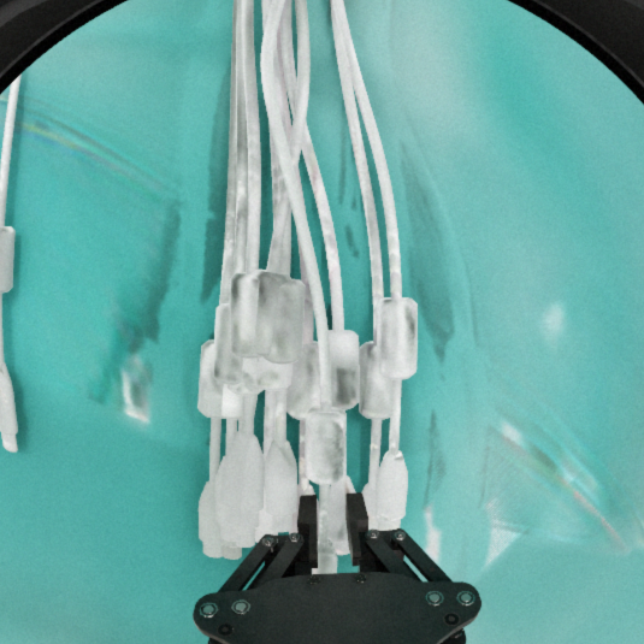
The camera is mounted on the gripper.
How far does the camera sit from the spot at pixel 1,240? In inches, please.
5.5 inches
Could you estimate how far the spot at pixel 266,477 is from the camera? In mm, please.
168 millimeters
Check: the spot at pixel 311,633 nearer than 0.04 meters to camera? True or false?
false
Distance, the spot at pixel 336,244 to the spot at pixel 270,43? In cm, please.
8.5 centimeters
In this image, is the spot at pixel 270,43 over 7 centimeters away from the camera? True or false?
true
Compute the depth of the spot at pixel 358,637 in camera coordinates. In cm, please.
8.7 centimeters
